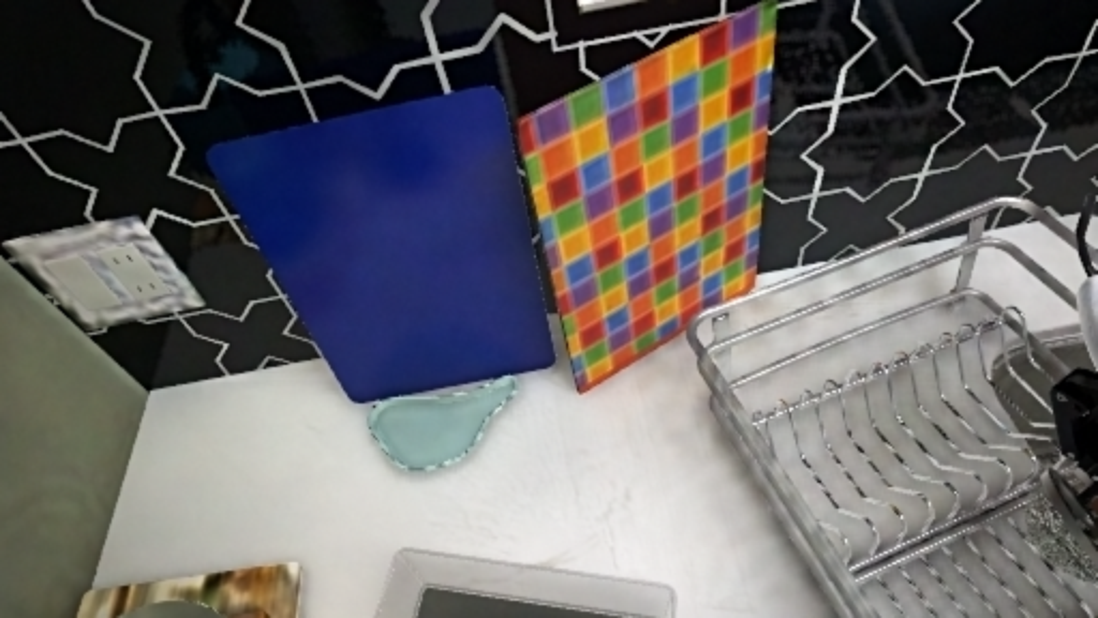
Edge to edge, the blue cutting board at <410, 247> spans 22 cm.
